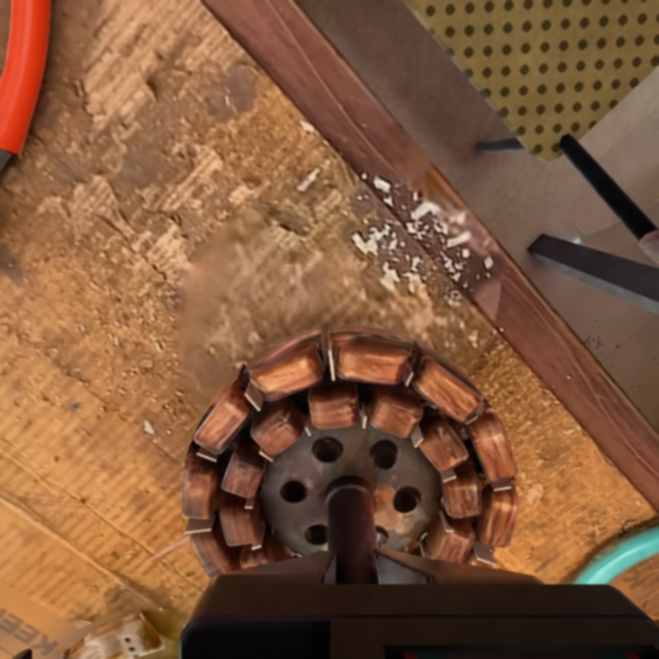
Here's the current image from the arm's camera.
Tell me the distance between the camera and the spot at pixel (x=428, y=496). Tell me briefly. -> Around 7.5 inches.
Say the depth of the spot at pixel (x=216, y=516). Tell me briefly. -> I'd say 7.6 inches.
From this vantage point, how far off is the spot at pixel (x=528, y=591)? Tell me briefly. -> Depth: 2.9 inches.
Check whether the spot at pixel (x=253, y=559) lies at a greater depth than the spot at pixel (x=464, y=9). Write 1 for yes and 0 for no. -> 0
How much is the distance from the spot at pixel (x=216, y=516) to the spot at pixel (x=464, y=9)? Tell me briefly. -> approx 24.9 inches
